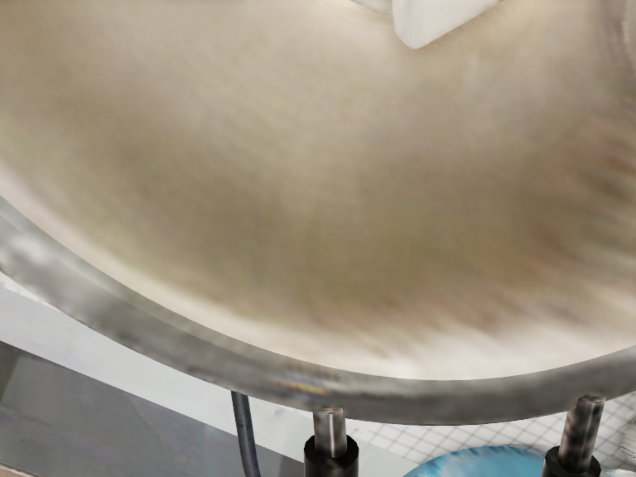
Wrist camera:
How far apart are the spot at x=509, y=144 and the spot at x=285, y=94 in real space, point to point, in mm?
35 mm
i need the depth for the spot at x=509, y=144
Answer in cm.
10.2 cm
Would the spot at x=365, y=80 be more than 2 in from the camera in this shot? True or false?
true
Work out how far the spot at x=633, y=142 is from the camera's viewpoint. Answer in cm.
9.3 cm
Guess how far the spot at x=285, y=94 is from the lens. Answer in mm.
104 mm
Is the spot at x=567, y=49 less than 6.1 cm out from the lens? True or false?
false
